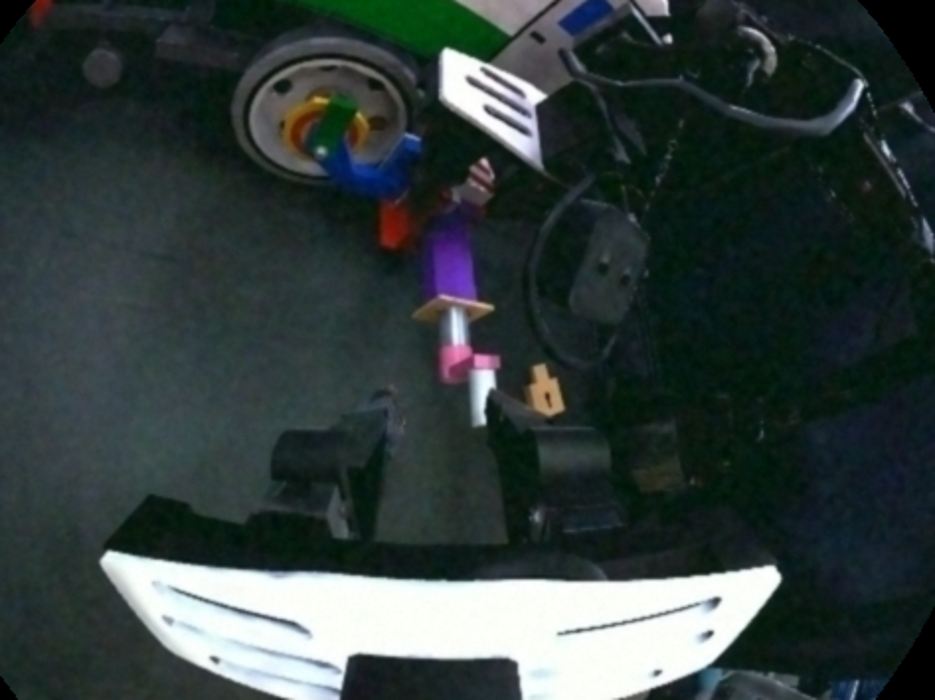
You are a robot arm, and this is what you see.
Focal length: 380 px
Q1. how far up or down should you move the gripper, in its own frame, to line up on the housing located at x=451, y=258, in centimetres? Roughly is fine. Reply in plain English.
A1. The up/down move of the end effector in its own frame that lines it up with the housing located at x=451, y=258 is 6 centimetres up.

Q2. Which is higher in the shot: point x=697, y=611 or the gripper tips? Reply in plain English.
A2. The gripper tips are higher in the shot.

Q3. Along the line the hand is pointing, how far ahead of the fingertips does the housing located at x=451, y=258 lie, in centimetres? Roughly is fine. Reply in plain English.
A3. Projected onto the approach axis, the distance from the fingertips to the housing located at x=451, y=258 comes to 9 centimetres.

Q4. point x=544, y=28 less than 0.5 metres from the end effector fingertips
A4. yes

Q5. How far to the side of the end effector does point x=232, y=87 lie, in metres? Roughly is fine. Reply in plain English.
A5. I need to move sideways to line up with point x=232, y=87, and the move is 0.20 metres left.

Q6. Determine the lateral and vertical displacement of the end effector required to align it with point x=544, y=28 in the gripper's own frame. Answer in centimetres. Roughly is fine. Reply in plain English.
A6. The alignment correction needed for point x=544, y=28 in gripper coordinates is 6 centimetres right and 21 centimetres up.

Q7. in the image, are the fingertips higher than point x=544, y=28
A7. No.

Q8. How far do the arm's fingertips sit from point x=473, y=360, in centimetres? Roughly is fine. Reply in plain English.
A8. The gap between the jaw tips and point x=473, y=360 is about 4 centimetres.

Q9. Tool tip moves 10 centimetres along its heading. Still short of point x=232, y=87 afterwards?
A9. yes

